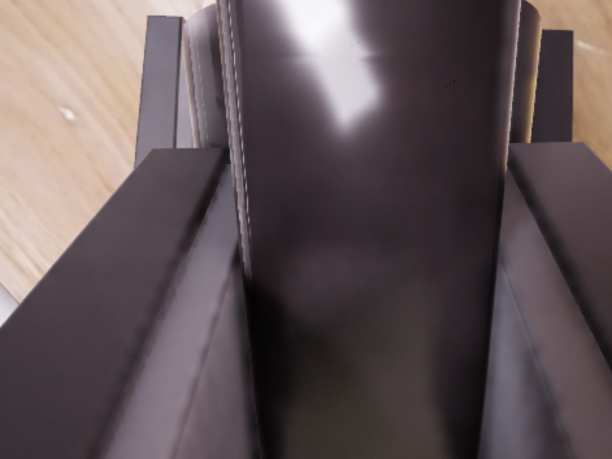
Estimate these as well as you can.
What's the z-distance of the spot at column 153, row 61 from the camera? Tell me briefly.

Estimated at 5.6in.

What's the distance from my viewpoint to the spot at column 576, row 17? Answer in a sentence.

The camera is 8.8in from the spot at column 576, row 17.

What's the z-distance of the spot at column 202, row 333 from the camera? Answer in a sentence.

Its depth is about 1.5in.

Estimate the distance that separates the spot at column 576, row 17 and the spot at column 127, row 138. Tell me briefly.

Just about 5.6in.

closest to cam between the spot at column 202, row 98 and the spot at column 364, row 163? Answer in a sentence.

The spot at column 364, row 163 is the nearer one.

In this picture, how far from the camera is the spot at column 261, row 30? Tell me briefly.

Roughly 1.5in.

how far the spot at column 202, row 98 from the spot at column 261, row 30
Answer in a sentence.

They're about 1.0in apart.

